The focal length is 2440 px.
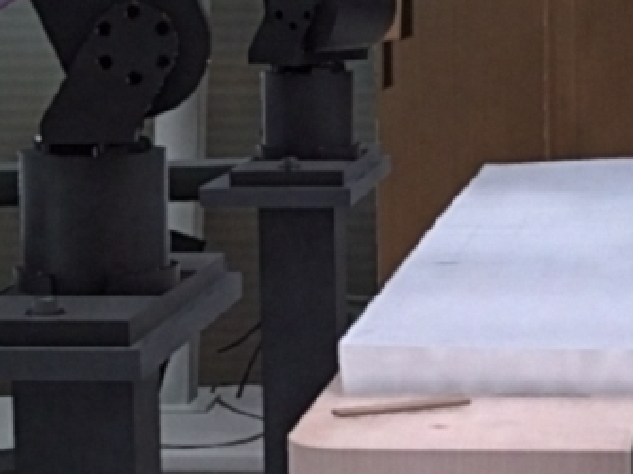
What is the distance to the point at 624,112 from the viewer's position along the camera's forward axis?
102.58 inches

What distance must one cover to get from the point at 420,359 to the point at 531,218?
1.410ft

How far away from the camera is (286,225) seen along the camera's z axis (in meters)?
1.644

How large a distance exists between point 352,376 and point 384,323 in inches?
2.16

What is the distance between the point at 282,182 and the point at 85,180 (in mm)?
548

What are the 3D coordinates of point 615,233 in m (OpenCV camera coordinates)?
(0.159, -0.002, 1.294)

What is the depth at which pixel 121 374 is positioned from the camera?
0.941 meters

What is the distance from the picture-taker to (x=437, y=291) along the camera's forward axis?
109.5 cm

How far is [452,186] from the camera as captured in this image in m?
3.133

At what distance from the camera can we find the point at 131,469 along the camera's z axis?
1035mm

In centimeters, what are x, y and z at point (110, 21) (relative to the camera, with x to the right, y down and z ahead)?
(-8.3, -8.7, 99.7)

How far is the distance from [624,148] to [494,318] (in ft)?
5.301

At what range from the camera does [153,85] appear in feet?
3.282

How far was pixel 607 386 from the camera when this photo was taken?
94.3 cm

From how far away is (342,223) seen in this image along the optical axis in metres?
1.679

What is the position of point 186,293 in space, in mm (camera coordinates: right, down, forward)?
(-56, 24, 1055)
